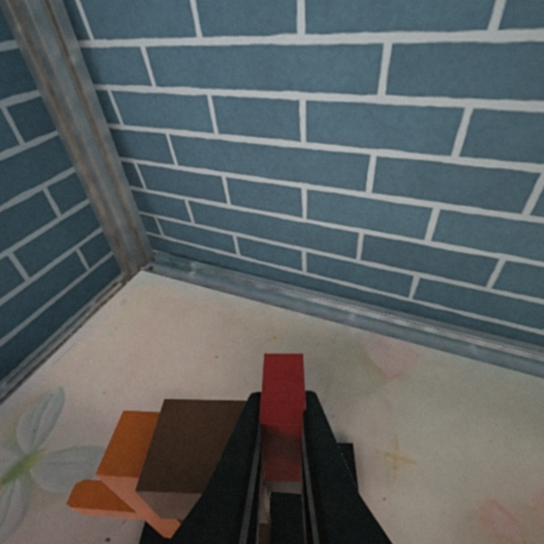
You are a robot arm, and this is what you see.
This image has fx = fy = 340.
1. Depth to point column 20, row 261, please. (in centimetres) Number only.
35.7
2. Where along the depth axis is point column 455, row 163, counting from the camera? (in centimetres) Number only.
25.8
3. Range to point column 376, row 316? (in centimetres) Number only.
38.5
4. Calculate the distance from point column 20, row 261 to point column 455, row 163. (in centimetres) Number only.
42.5
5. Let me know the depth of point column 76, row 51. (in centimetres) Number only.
31.3
